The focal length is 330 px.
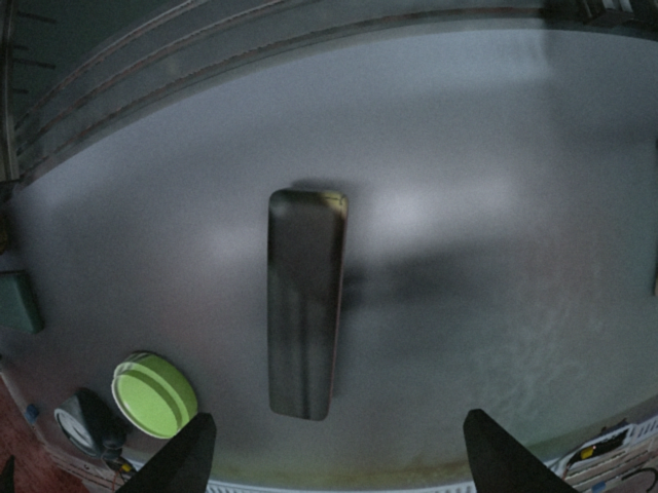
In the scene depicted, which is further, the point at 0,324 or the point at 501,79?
the point at 0,324

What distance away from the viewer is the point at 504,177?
0.173 meters

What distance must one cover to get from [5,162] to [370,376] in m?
0.419

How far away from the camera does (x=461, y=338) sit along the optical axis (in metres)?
0.201

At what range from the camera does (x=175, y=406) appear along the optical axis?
224mm

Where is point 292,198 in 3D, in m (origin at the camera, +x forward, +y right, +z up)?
(0.164, -0.019, 0.024)

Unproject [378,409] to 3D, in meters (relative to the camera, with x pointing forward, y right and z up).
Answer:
(0.224, 0.038, -0.124)

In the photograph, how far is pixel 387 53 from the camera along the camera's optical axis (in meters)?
0.165

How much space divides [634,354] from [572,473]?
176 mm

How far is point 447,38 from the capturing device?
15.7cm

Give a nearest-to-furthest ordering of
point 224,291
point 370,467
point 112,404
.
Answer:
point 224,291 < point 370,467 < point 112,404

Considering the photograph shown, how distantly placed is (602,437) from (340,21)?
44.6 cm

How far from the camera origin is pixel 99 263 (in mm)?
231

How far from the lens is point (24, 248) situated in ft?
0.814

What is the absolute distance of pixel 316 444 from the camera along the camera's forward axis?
0.243 meters

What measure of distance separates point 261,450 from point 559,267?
0.288 m

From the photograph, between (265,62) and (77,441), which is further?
(77,441)
